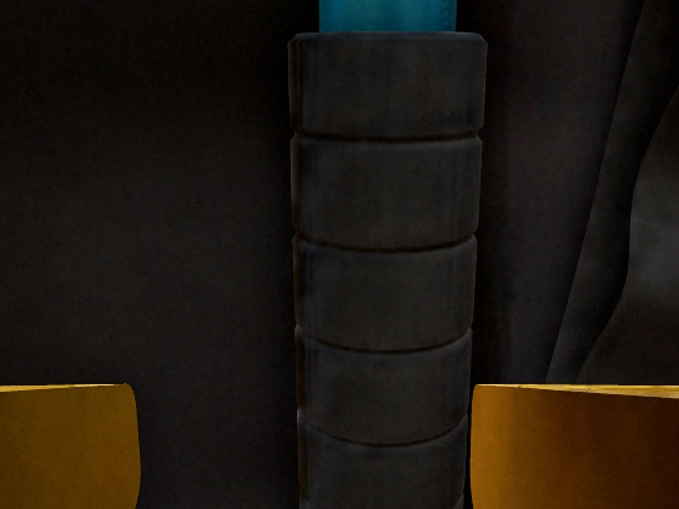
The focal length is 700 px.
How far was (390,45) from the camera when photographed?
76mm

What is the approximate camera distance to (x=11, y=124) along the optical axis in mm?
97

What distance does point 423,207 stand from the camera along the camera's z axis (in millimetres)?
82

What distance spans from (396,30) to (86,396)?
5.2cm

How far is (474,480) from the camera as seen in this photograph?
85mm

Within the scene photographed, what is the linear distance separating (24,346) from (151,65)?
45mm

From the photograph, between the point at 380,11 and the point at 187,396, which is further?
the point at 187,396

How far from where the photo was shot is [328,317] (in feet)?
0.29

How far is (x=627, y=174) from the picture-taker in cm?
11.1

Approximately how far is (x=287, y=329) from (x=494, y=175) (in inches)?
1.63

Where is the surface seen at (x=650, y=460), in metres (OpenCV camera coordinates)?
(0.014, 0.009, 0.031)

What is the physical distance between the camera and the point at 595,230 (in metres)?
0.11

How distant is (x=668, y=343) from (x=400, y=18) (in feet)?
0.21

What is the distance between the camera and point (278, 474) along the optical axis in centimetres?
11.7

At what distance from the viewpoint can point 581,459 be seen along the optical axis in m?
0.04

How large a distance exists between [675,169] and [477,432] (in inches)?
1.98

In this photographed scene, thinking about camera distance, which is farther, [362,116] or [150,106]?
[150,106]

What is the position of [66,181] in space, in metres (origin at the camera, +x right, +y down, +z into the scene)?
(-0.039, -0.010, 0.100)

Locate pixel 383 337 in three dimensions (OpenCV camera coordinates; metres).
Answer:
(0.005, 0.010, 0.086)

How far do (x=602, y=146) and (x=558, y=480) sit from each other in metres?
0.08
